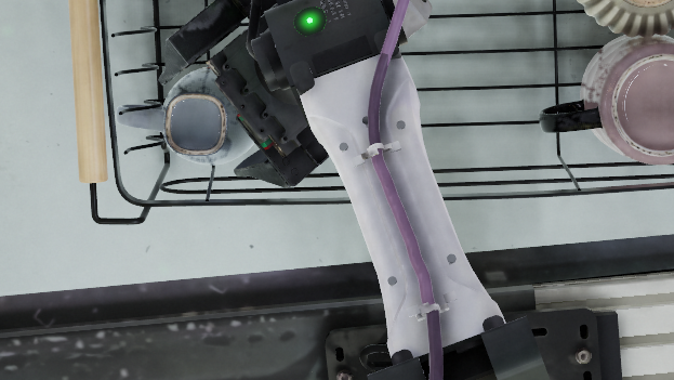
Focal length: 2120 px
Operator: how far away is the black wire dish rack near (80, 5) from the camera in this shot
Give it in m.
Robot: 1.34 m.
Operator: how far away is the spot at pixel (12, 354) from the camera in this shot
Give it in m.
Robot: 1.57 m.
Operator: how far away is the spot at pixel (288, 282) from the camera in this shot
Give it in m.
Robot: 1.59 m.
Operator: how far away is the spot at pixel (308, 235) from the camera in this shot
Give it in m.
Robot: 1.56 m.
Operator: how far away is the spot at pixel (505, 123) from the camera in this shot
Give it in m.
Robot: 1.52 m.
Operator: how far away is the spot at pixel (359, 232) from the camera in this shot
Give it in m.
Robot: 1.56 m.
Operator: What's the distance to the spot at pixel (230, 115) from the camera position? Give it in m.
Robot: 1.44 m.
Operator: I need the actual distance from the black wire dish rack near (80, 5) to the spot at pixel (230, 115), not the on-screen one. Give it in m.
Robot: 0.15 m.
